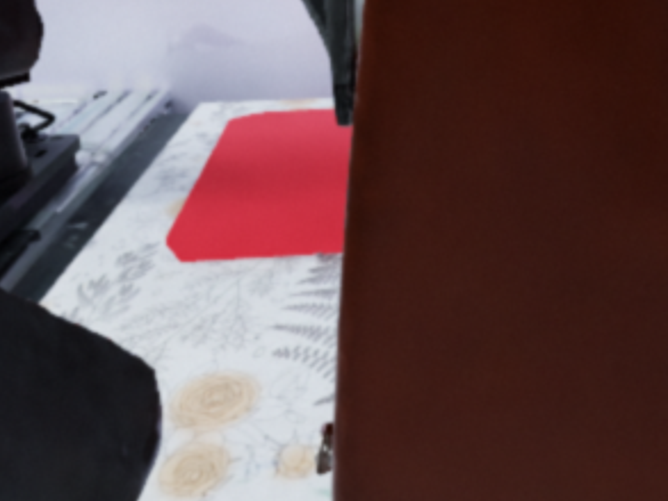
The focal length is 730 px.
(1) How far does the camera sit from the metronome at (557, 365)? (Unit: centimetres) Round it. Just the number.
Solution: 13
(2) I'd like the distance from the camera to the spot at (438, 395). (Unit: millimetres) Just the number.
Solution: 137
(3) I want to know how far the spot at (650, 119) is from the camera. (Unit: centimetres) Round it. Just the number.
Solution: 10
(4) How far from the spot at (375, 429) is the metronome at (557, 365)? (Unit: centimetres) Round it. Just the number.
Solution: 4
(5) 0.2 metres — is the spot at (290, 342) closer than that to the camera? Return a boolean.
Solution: false
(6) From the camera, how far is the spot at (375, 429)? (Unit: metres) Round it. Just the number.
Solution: 0.14
